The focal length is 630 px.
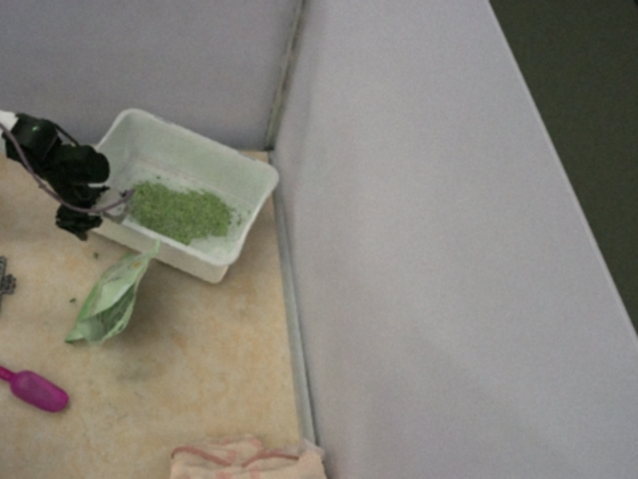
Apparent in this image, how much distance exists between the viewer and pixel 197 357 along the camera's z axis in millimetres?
1410

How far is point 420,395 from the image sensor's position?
2.853 ft

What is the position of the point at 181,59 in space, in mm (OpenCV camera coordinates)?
(-336, -440, 1533)

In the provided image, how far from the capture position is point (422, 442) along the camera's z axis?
865 millimetres

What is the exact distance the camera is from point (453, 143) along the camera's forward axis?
764 millimetres

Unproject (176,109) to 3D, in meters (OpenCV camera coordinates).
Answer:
(-0.381, -0.346, 1.673)

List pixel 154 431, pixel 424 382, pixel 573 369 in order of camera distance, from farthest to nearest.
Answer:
1. pixel 154 431
2. pixel 424 382
3. pixel 573 369

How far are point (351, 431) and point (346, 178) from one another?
0.471 metres

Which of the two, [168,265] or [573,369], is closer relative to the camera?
[573,369]

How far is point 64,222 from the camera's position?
1.248 m

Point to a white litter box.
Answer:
(177, 164)

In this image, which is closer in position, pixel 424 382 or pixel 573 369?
pixel 573 369

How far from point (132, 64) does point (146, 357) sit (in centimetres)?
70.3

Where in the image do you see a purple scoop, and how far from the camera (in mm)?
(39, 387), 1263 mm

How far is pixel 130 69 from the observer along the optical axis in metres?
1.537

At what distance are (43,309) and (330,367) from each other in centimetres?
65.1

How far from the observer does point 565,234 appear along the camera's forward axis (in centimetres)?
56.1

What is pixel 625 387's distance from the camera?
0.492 m

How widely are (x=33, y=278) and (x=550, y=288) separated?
1205 mm
